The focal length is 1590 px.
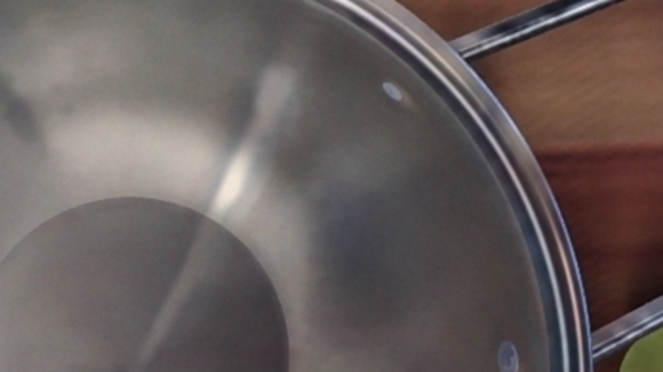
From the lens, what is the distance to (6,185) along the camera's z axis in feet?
0.615

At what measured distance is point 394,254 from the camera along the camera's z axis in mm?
184

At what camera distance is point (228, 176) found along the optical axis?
0.188 metres

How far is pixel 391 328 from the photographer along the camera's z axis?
0.609ft

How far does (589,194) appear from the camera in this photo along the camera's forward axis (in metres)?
0.192

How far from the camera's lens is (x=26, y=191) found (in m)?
0.188

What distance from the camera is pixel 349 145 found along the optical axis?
0.181 m

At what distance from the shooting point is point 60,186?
0.618 feet

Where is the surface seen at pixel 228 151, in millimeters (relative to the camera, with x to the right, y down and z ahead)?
(-12, -4, 187)

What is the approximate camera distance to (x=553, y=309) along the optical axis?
0.525ft

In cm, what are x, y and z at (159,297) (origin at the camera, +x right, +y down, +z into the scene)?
(-2.1, 1.3, 18.9)

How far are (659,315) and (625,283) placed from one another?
28 mm

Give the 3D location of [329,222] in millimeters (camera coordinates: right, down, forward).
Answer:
(0, 4, 187)
